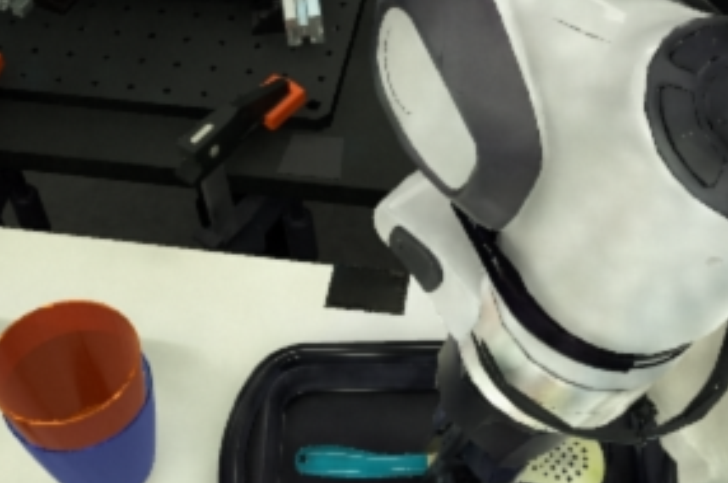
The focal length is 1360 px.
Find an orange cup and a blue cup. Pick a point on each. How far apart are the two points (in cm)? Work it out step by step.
Orange cup: at (34, 367), depth ~ 73.5 cm
Blue cup: at (115, 461), depth ~ 71.9 cm
Gap in the image plane ~ 6.9 cm
Depth gap = 73.5 - 71.9 = 1.6 cm
Distance = sqrt(gap in the image plane**2 + depth gap**2) = sqrt(6.9**2 + 1.6**2) = 7.1 cm
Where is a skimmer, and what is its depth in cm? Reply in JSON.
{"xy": [314, 463], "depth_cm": 71.1}
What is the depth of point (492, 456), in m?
0.603
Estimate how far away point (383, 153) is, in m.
0.915
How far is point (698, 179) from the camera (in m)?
0.411
